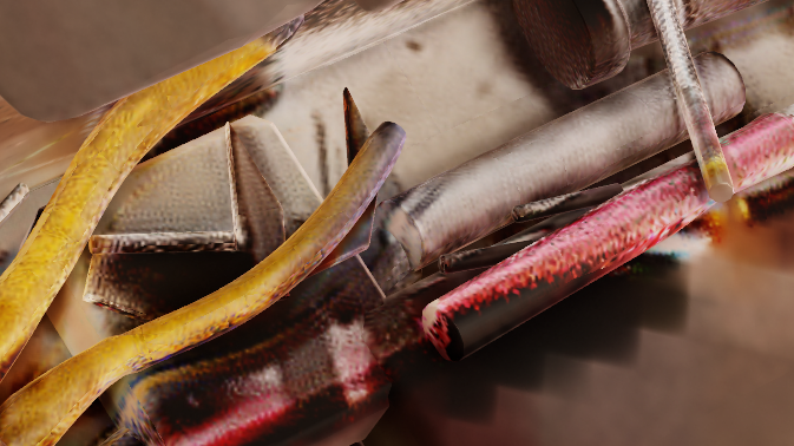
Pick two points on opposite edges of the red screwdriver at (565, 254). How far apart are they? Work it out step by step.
Real size ≈ 1.3 cm
Edges: (552, 231), (584, 286)
Size in the image = √((584 − 552)² + (286 − 231)²) = 64 px
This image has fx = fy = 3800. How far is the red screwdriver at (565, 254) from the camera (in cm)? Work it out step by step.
Distance = focal length × real size ÷ size in the image = 3800 × 1.3 ÷ 64 = 77.2 cm
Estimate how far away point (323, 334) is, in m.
0.78
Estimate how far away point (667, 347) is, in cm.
79.3
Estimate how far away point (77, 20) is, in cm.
66.7
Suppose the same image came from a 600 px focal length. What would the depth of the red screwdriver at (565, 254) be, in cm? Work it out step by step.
Distance = focal length × real size ÷ size in the image = 600 × 1.3 ÷ 64 = 12.2 cm
